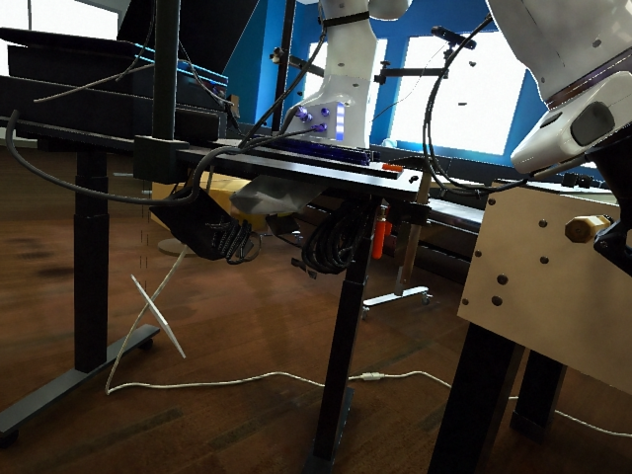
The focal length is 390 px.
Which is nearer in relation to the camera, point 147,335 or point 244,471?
point 244,471

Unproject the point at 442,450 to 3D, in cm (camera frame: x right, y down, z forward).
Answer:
(30.1, 50.7, 91.8)

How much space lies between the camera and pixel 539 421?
1.294 metres

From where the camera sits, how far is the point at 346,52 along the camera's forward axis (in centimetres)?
78.6

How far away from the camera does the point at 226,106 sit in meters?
1.035

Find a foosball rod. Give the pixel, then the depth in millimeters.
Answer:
[584, 232], 514 millimeters

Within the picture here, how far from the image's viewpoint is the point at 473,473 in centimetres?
86.9

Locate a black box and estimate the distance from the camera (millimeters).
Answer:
[203, 124], 705 millimeters

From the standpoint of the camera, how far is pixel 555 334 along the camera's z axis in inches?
27.62

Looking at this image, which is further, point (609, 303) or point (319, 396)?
point (319, 396)

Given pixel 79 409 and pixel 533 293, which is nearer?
pixel 533 293

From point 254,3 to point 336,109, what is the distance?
405 millimetres

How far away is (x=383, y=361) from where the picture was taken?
1.647 metres

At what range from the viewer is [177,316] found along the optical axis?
1746 mm

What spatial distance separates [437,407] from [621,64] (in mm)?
1377

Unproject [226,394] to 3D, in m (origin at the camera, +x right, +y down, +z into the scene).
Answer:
(-0.300, 0.528, 1.299)

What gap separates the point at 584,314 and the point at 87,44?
1005 mm

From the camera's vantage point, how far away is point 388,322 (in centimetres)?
202.6

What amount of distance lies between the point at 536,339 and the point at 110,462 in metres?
1.045
